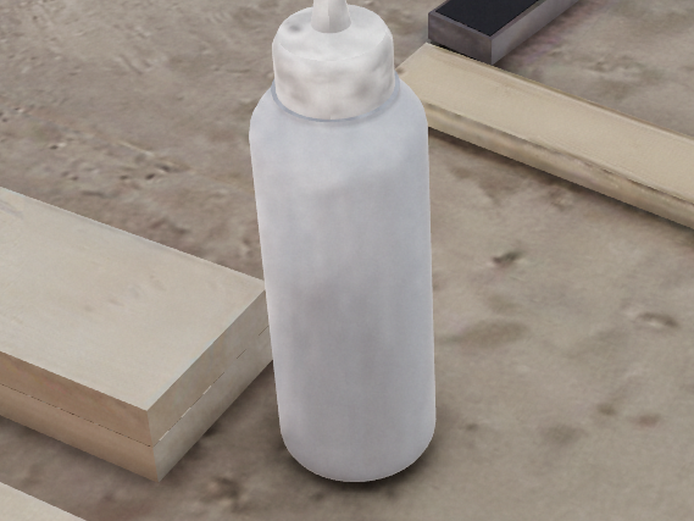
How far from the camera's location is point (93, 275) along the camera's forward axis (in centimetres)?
63.8

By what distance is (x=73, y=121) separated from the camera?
0.78 meters

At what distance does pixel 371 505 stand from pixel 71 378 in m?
0.11

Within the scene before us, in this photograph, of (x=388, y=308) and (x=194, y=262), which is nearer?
(x=388, y=308)

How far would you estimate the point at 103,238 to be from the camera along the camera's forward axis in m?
0.65

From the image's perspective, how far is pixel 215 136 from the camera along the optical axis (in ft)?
2.52

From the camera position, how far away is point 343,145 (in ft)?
1.67

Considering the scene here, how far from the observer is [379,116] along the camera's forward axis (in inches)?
20.12

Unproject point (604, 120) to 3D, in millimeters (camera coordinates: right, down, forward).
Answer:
(110, -60, 739)

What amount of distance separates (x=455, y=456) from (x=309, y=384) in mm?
69

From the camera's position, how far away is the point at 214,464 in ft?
2.00

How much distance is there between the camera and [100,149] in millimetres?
765

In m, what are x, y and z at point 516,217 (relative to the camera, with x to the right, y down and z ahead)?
(0.070, -0.018, 0.711)

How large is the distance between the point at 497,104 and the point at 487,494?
220 mm

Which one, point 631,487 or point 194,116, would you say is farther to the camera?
point 194,116

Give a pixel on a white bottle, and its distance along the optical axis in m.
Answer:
(375, 337), 0.550 m

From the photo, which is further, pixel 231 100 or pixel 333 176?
pixel 231 100

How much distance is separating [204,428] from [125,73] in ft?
0.82
